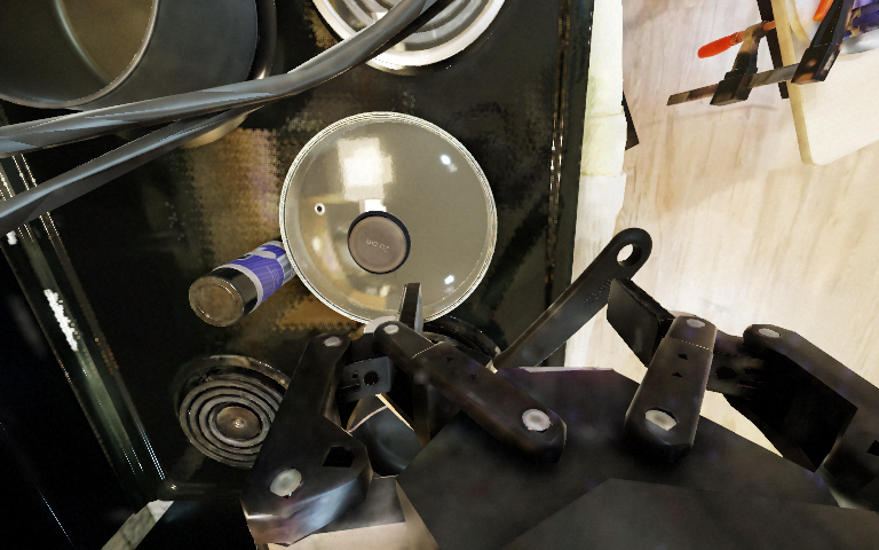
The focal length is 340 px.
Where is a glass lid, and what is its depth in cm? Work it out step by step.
Pixel: (417, 226)
Edge pixels: (279, 219), (496, 215)
Apparent span = sqrt((496 - 279)^2 + (219 - 215)^2) = 217 px
Actual span: about 20.4 cm
Distance = focal length * actual span / apparent span = 340 * 20.4 / 217 = 32.0 cm
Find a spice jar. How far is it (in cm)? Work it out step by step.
Pixel: (274, 266)
Edge pixels: (245, 254), (275, 291)
Apparent span = sqrt((275 - 245)^2 + (291 - 254)^2) = 48 px
Actual span: about 4.2 cm
Distance = focal length * actual span / apparent span = 340 * 4.2 / 48 = 29.8 cm
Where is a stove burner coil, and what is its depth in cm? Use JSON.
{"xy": [248, 411], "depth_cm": 42.5}
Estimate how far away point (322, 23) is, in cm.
29.3
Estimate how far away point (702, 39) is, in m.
1.053
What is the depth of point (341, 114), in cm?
31.7
